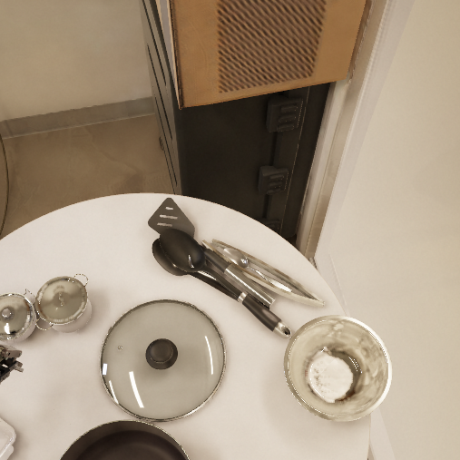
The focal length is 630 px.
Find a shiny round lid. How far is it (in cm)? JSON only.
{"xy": [14, 321], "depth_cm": 121.5}
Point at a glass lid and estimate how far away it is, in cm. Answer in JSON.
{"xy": [177, 370], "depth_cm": 119.4}
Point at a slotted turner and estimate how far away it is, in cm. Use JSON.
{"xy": [252, 288], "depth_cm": 127.7}
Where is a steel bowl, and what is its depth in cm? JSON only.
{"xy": [336, 361], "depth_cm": 123.7}
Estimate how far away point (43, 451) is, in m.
1.16
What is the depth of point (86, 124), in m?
2.35
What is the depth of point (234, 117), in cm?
146.6
